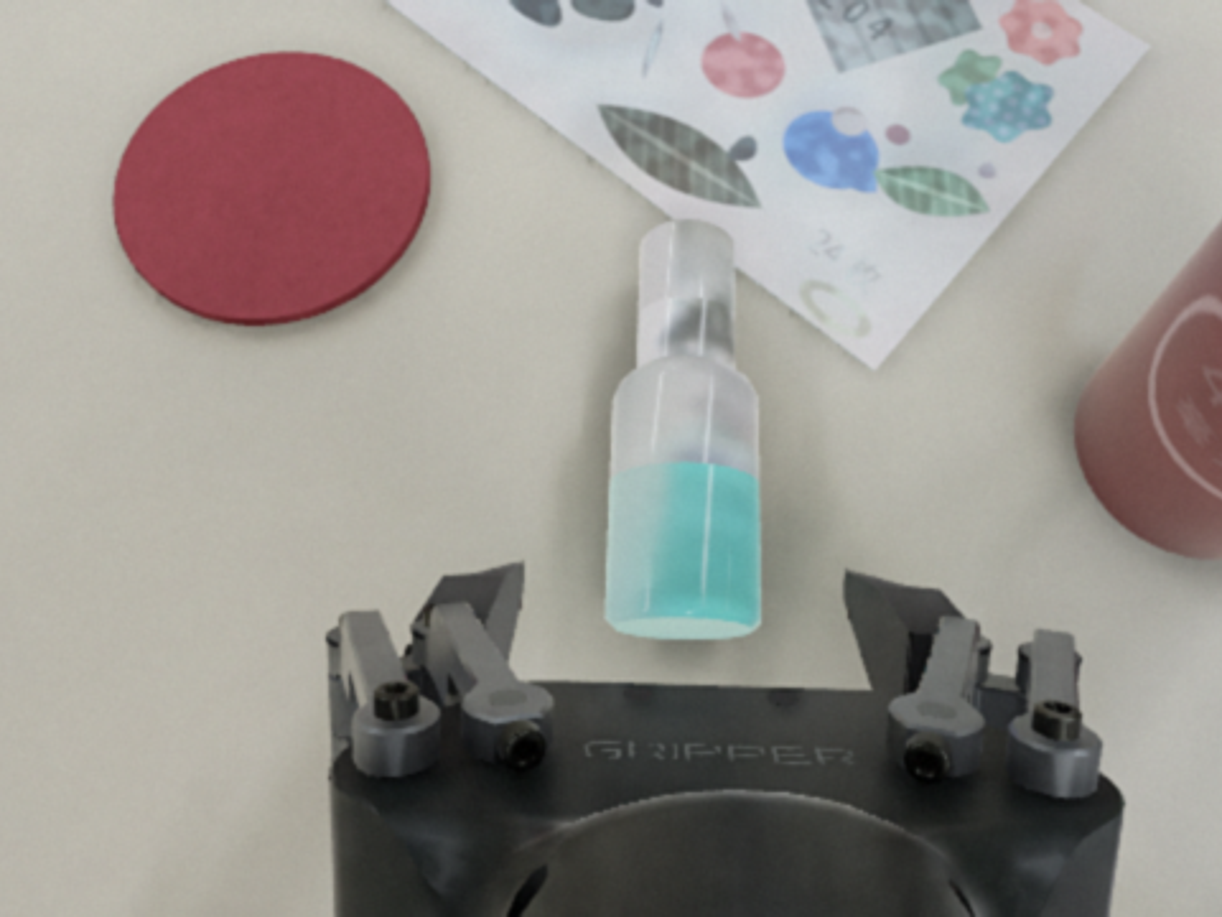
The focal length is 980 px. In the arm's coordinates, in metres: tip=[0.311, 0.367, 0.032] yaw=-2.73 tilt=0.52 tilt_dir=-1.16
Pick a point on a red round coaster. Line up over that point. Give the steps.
Red round coaster: pixel (243, 212)
Where the gripper would land: (677, 584)
Error right in the picture ≈ -0.126 m
Error up in the picture ≈ 0.104 m
Picture right, in the arm's axes = (cos(yaw), sin(yaw)) = (cos(-2.73), sin(-2.73)) = (-0.916, -0.400)
Picture up, in the arm's axes = (-sin(yaw), cos(yaw)) = (0.400, -0.916)
Move = error right · picture right + error up · picture up = -0.126 · (-0.916, -0.400) + 0.104 · (0.400, -0.916) = (0.157, -0.045) m
Goal = tip + move = (0.311, 0.367) + (0.157, -0.045) = (0.468, 0.322) m
Distance to move = √(0.157² + (-0.045)²) = 0.163 m
Lined up before the move (within 0.02 m)? 0.163 ≥ 0.02, so no
